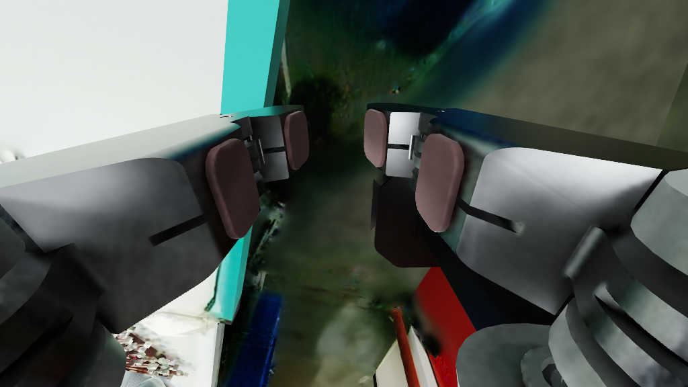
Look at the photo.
How far are the surface at (452, 132) and the surface at (15, 326) from each other? Answer: 87 mm
Between the surface at (392, 255) and the surface at (150, 383), which is further from where the shot was taken? Answer: the surface at (392, 255)
Let me check the distance from the surface at (382, 189) to the surface at (304, 156). Answer: 687 mm
How far off is the surface at (452, 132) from whoever took this picture? Answer: 61 mm
the surface at (81, 255) or the surface at (382, 189) nearer to camera Answer: the surface at (81, 255)
